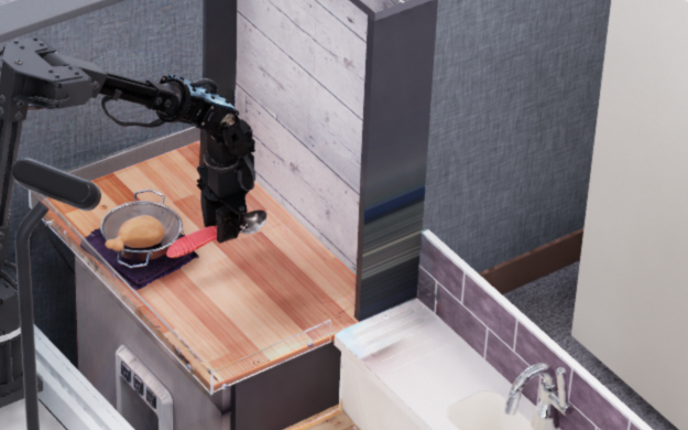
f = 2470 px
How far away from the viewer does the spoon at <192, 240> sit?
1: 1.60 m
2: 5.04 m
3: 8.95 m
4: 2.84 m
4
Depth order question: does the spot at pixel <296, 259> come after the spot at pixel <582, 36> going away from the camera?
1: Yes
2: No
2
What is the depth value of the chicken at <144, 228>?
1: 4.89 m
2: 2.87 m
2
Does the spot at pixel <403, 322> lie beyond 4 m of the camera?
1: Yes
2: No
2
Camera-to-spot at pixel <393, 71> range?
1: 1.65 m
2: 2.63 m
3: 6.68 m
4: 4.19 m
2
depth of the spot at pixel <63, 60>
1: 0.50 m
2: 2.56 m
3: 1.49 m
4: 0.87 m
2
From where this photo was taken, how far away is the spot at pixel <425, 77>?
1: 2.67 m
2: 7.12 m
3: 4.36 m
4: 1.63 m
1
